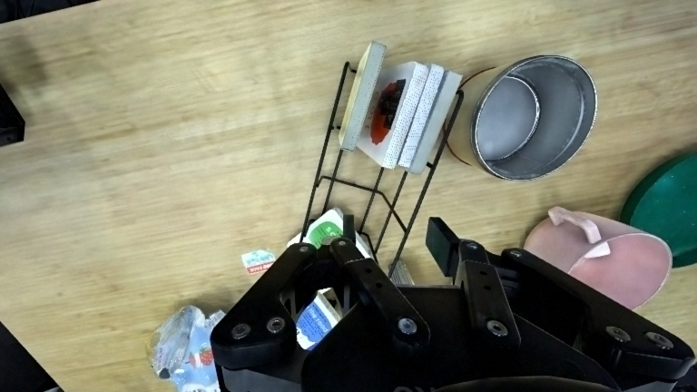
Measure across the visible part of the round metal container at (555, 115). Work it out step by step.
Actual size ≈ 12.1 cm
Edge pixels: (509, 180), (536, 56)
Size in pixels = √((536 - 509)² + (180 - 56)²) = 127 px
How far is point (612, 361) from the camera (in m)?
0.07
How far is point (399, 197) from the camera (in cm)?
34.1
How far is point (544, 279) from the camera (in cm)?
9.8
